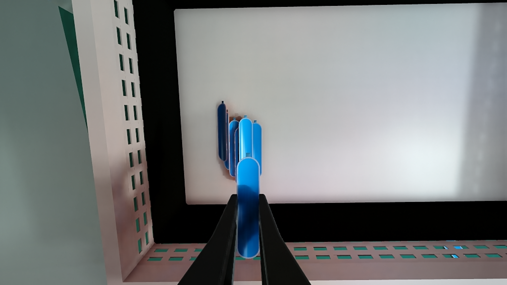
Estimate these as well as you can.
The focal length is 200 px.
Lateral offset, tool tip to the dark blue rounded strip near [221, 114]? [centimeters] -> left 3.1 centimeters
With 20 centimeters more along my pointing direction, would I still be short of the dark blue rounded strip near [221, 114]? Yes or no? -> no
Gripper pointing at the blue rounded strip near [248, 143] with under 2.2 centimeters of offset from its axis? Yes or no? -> no
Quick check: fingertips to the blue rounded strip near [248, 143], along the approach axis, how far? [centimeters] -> around 9.0 centimeters
